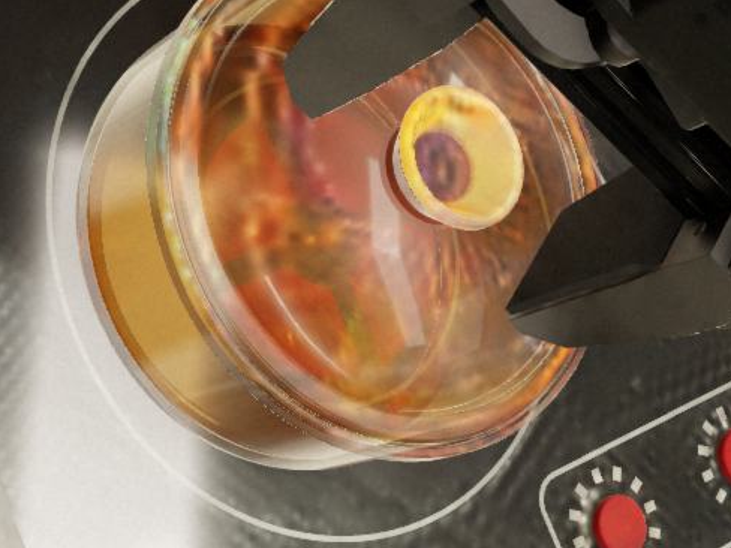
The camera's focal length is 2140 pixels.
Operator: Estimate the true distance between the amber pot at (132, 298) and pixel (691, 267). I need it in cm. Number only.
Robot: 9.1
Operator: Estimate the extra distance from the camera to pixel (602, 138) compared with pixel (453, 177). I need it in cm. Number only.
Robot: 9.1
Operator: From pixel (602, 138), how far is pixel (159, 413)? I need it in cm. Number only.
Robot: 11.9
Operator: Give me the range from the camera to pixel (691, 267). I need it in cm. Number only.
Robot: 29.9
